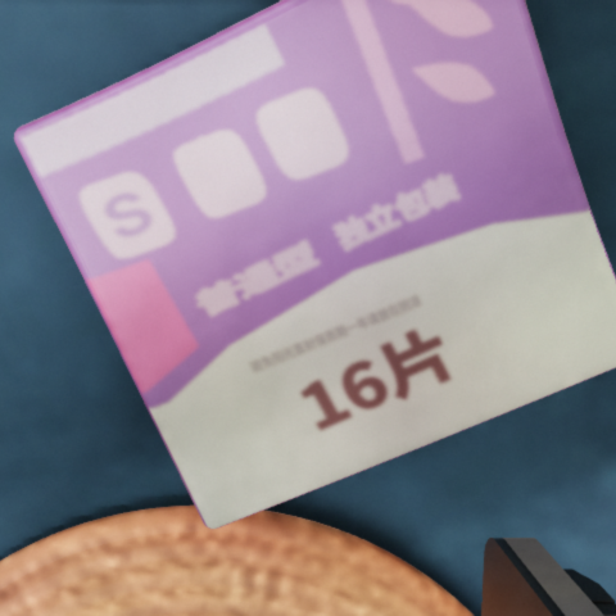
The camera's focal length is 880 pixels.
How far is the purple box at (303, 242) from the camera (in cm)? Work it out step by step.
Physical size: about 6.7 cm
Edge pixels: (106, 324), (565, 136)
Apparent size = sqrt((565 - 106)^2 + (324 - 136)^2) = 496 px
Distance from the camera = focal length * physical size / apparent size = 880 * 6.7 / 496 = 11.9 cm
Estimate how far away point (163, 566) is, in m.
0.175
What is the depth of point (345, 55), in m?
0.113
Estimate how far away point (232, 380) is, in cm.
12.4
